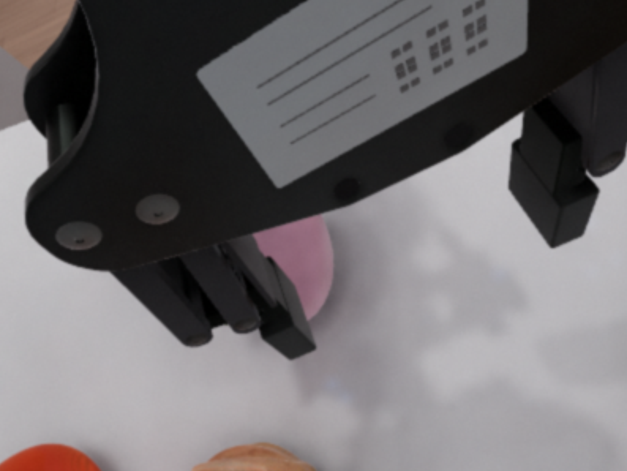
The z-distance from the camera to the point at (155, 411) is 0.241 m.
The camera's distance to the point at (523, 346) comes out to 0.194 m.
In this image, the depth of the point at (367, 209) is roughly 0.241 m.
